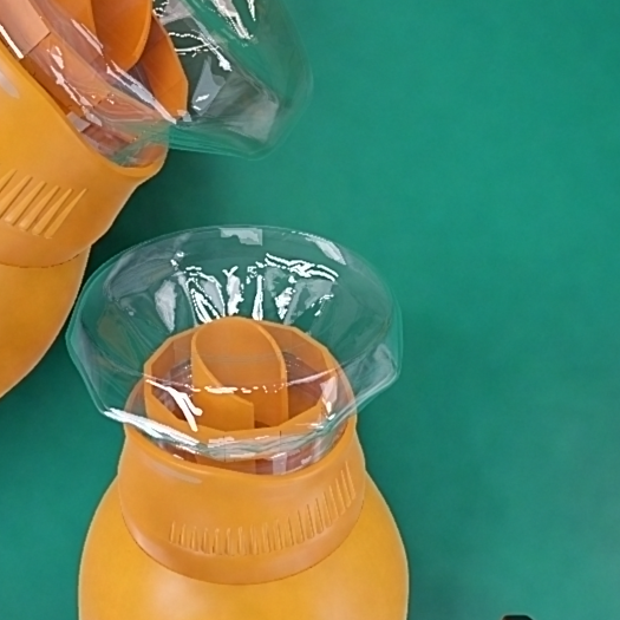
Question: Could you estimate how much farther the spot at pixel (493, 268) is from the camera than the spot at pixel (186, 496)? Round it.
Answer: Looks like 3 centimetres.

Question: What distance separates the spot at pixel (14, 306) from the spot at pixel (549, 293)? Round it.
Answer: ~12 centimetres

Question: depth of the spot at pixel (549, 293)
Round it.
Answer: The camera is 17 centimetres from the spot at pixel (549, 293).

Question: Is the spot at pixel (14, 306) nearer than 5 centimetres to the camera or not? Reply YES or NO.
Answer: NO

